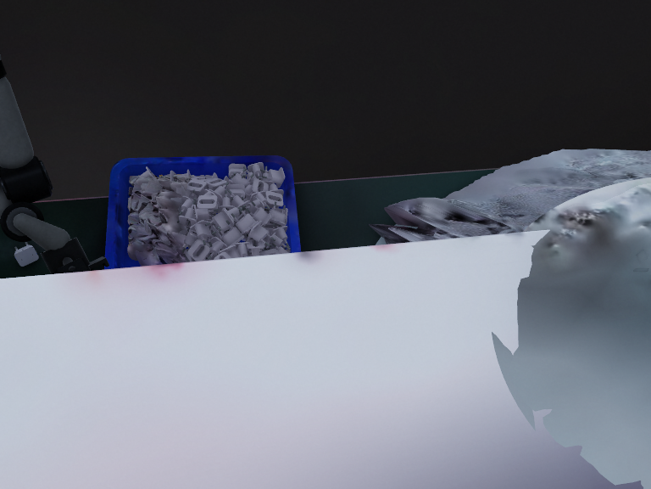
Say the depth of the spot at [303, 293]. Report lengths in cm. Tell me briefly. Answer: 69.8 cm or so.
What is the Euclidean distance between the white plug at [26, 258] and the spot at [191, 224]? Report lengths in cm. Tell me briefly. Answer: ~29.8 cm
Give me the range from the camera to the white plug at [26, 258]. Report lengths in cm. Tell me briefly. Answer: Looks like 115.8 cm.
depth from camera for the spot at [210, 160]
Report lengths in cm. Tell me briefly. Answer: It's roughly 127.4 cm from the lens.
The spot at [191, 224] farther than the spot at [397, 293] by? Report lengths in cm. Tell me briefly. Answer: By about 45.6 cm.
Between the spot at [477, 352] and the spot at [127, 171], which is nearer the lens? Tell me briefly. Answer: The spot at [477, 352] is closer.
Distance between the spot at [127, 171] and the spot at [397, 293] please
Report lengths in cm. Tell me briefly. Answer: ~73.8 cm
